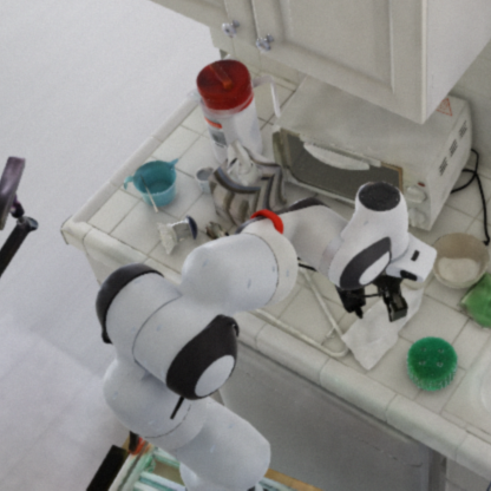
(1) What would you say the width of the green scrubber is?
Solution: Approx. 0.10 m.
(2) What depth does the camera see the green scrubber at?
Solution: Approx. 2.07 m.
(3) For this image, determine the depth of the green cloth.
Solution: Approx. 2.18 m.
